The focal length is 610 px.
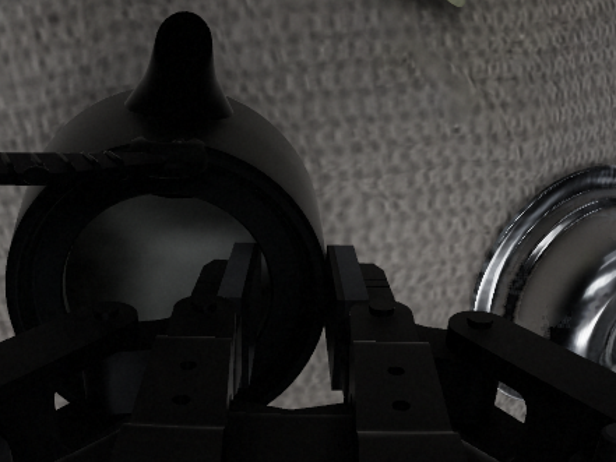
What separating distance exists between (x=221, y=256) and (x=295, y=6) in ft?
0.336

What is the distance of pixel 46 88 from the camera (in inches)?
8.60

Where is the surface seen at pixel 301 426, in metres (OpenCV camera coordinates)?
(-0.001, 0.028, 0.084)

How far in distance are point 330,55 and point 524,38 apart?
0.288 feet

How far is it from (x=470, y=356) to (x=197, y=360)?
49 millimetres

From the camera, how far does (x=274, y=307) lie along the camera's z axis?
0.154 m

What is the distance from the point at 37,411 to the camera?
0.299 ft

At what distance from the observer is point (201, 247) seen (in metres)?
0.192

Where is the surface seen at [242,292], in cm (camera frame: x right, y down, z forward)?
(-1.3, 1.3, 12.7)

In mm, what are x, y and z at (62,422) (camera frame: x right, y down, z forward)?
(-46, 38, 107)

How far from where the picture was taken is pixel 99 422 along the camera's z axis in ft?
0.358

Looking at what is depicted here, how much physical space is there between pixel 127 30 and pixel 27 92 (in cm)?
4.8

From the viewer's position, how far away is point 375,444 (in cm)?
6.7

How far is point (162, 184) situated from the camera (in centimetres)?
13.9

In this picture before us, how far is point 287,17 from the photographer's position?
0.226 m

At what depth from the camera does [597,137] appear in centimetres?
26.8
